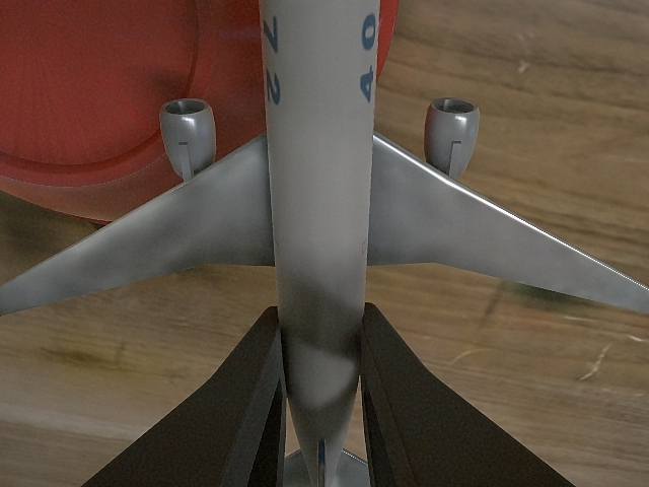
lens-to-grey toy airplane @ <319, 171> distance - 8.2 cm
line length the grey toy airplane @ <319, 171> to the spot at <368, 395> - 4.7 cm
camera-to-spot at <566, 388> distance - 25.1 cm
